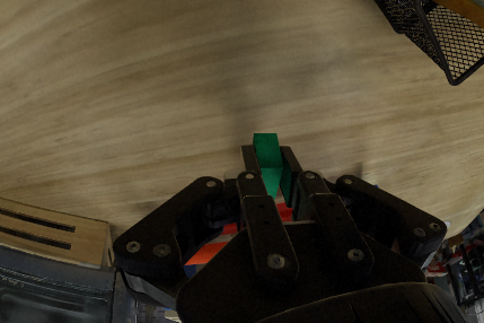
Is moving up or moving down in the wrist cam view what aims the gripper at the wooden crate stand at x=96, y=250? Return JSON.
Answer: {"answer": "down"}
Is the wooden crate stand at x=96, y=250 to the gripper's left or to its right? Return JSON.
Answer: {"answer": "left"}
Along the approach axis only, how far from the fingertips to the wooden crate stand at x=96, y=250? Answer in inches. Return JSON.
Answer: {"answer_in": 3.0}
